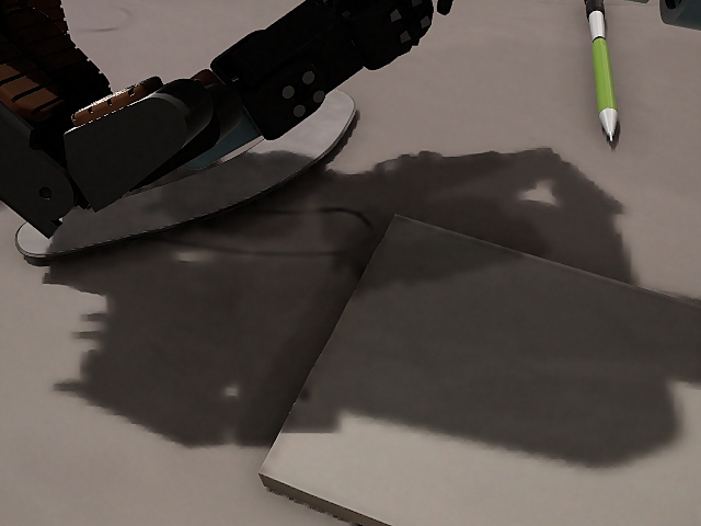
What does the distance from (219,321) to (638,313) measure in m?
0.121

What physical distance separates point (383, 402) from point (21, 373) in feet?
0.302

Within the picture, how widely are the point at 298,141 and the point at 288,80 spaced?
0.212ft

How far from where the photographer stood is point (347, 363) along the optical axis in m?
0.227

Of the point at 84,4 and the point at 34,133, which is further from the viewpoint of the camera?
the point at 84,4

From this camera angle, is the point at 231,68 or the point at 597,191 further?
the point at 597,191

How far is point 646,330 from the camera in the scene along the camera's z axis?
0.248 m

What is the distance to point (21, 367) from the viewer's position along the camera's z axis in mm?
221

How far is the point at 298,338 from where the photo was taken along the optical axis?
23.9cm

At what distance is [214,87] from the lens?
0.194 m

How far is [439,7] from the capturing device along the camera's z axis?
16.8 cm

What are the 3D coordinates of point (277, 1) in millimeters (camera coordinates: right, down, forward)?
(-34, -122, 406)

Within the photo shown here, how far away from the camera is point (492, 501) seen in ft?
0.651

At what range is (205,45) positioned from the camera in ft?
1.198

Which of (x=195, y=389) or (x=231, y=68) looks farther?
(x=231, y=68)

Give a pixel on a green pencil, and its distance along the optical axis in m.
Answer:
(593, 14), 0.410 m

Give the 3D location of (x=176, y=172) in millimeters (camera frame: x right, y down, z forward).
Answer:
(-59, -30, 293)
